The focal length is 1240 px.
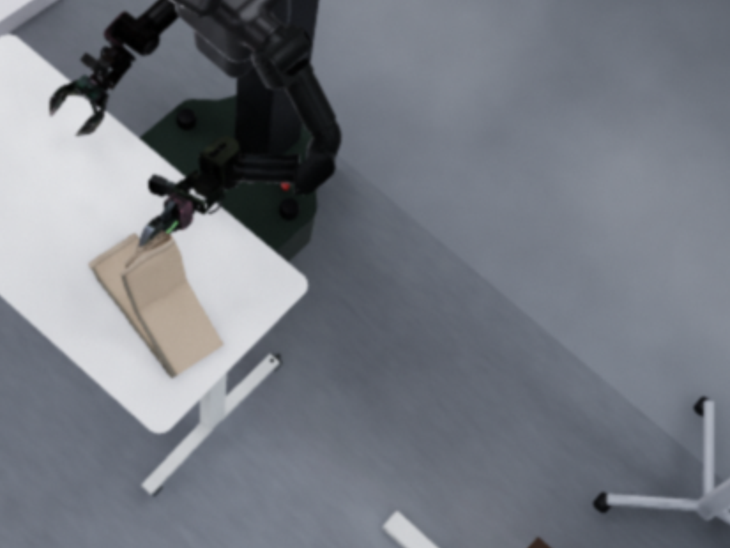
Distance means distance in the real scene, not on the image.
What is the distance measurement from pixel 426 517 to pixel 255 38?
1.70 meters

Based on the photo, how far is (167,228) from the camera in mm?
3134

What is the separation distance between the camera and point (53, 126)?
3522 millimetres

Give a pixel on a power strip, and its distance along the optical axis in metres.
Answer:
[418,543], 3.912 metres

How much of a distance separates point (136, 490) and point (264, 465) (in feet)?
1.35

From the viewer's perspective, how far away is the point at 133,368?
324.8cm

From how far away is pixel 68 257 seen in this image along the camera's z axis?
11.018 ft

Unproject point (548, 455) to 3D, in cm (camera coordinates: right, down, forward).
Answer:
(60.5, 59.7, 412.2)

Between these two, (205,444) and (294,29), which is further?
(205,444)

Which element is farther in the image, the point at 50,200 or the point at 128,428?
the point at 128,428

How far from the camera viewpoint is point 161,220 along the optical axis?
3115 millimetres

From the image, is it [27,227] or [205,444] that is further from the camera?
[205,444]

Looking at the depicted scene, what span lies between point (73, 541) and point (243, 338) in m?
1.01

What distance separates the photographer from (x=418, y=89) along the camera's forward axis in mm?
4643

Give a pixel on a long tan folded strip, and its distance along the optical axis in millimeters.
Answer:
[170,338], 3227 millimeters

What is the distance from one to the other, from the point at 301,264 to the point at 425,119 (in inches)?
29.67

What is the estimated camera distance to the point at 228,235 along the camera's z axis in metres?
3.44

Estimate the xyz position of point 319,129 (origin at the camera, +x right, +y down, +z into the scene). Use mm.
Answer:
(-118, -368, 3180)

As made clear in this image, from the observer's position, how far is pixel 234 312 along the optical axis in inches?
131.86
